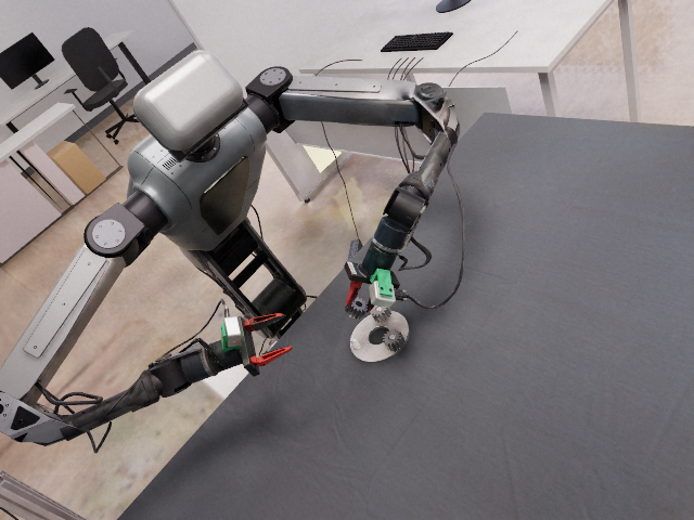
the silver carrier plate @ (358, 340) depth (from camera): 47 inches
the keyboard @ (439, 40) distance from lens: 96 inches
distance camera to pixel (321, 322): 51 inches
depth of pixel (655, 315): 37 inches
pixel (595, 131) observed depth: 54 inches
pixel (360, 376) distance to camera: 45 inches
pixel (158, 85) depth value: 36 inches
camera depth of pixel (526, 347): 40 inches
